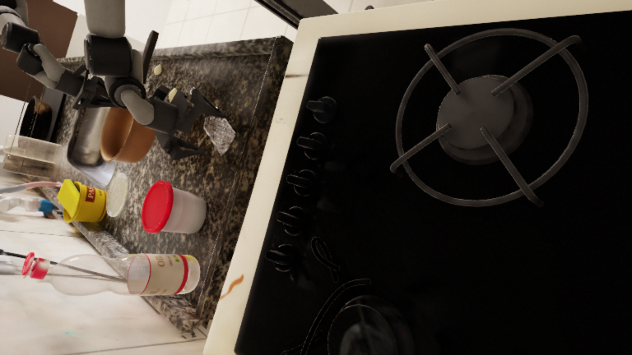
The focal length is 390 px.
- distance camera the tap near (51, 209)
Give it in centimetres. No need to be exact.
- Approx. 124 centimetres
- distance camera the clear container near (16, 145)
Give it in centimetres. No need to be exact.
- Approx. 152 centimetres
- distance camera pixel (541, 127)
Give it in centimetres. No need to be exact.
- Approx. 37 centimetres
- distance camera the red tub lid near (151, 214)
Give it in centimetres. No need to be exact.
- Approx. 79 centimetres
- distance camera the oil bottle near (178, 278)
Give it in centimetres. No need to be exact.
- Approx. 74 centimetres
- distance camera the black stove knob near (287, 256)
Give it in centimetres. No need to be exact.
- Approx. 53 centimetres
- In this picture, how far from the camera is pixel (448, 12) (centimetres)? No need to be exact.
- Approx. 47 centimetres
